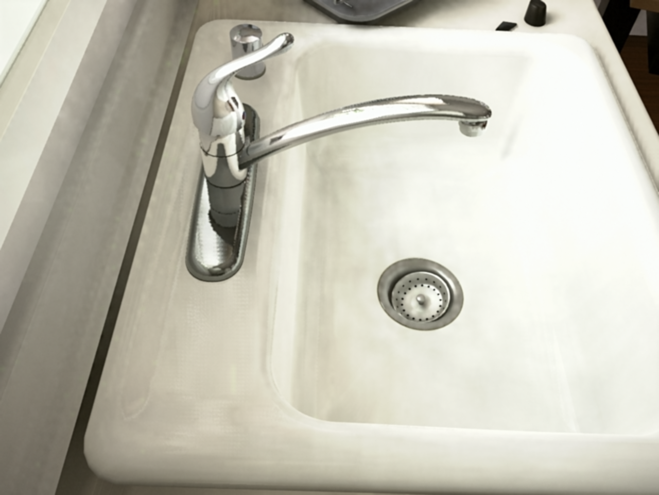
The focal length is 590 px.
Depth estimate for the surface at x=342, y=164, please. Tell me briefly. The camera is 36 inches from the surface at x=342, y=164.
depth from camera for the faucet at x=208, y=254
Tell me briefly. Somewhere near 22 inches.
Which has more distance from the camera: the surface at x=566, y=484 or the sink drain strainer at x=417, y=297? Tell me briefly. The sink drain strainer at x=417, y=297.
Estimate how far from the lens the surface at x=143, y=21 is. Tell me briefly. Depth: 27 inches.
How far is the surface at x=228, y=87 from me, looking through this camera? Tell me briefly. That's 21 inches.
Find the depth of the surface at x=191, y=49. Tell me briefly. Estimated at 31 inches.
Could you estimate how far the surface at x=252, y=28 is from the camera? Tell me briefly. 28 inches from the camera.
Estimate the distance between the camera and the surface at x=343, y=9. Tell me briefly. About 32 inches from the camera.
